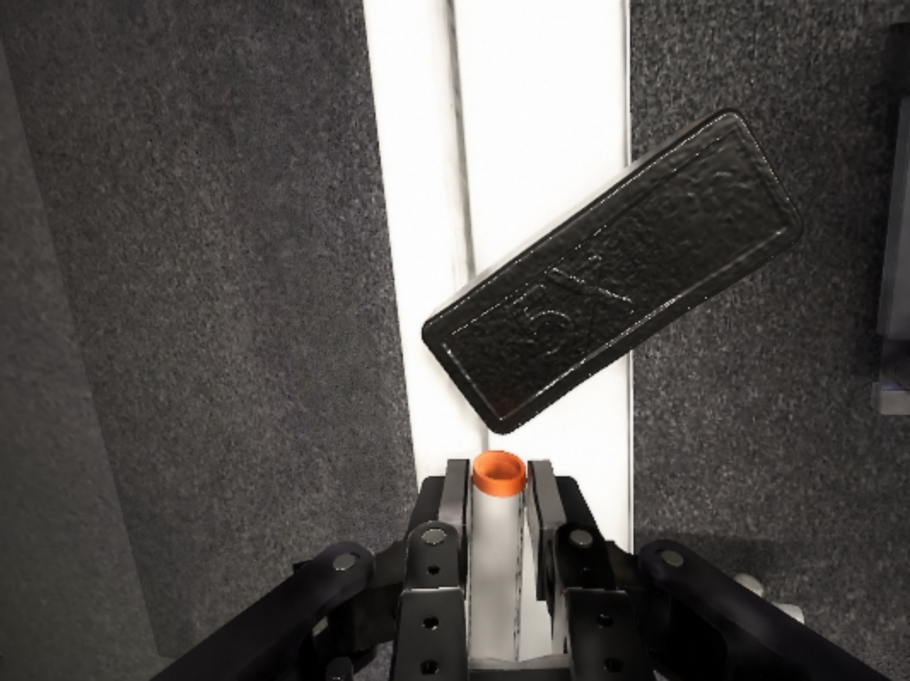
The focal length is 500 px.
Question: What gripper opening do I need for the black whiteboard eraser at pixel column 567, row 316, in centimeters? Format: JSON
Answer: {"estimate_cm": 5.1}

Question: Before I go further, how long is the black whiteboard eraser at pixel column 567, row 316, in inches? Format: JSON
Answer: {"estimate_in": 4.8}

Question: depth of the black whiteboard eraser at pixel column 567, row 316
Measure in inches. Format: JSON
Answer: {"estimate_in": 6.6}

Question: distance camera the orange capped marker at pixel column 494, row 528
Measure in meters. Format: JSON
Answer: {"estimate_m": 0.150}

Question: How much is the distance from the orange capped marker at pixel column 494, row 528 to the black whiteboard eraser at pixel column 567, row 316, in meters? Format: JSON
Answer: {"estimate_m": 0.072}

